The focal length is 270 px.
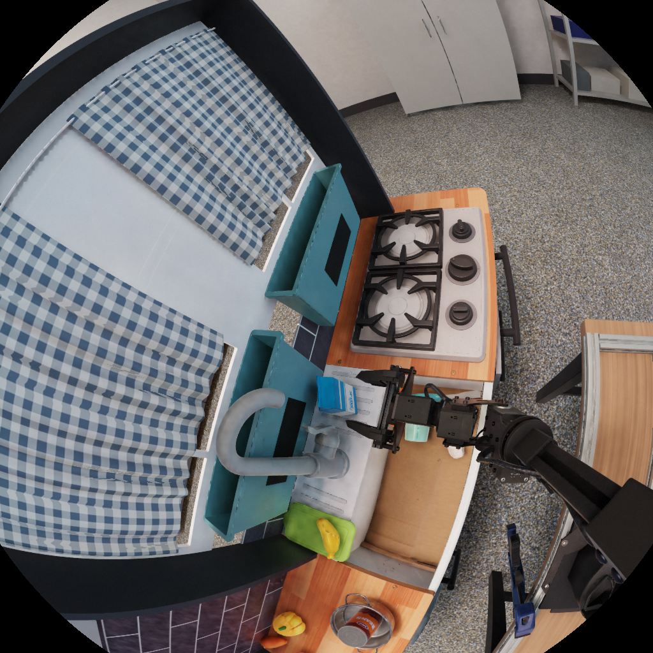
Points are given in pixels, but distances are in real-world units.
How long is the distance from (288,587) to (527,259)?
47.39 inches

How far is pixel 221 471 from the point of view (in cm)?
28.0

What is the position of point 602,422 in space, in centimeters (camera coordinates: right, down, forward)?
(35.7, 12.4, 20.1)

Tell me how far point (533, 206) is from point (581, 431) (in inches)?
42.85

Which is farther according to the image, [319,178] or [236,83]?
[319,178]

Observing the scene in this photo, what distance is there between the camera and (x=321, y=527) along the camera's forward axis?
0.314 meters

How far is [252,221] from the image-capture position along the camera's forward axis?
0.309 m

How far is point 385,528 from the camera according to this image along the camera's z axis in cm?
38.2

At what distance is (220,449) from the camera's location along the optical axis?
207 mm

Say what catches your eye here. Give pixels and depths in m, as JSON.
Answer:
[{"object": "tap lever", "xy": [331, 436], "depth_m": 0.350}, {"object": "yellow toy banana", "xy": [328, 537], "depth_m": 0.302}, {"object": "can", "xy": [365, 628], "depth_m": 0.194}, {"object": "tap spout", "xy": [249, 403], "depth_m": 0.222}]

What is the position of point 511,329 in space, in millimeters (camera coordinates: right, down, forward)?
(302, 5, 371)

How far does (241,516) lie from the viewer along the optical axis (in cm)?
24.8

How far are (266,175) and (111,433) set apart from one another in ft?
1.161

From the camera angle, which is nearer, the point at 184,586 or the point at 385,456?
the point at 184,586

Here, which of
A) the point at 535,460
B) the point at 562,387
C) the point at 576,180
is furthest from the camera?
the point at 576,180

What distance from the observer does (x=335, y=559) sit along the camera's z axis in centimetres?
30.2

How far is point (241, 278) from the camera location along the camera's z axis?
31.0 centimetres

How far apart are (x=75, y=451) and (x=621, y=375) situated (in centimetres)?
61.5
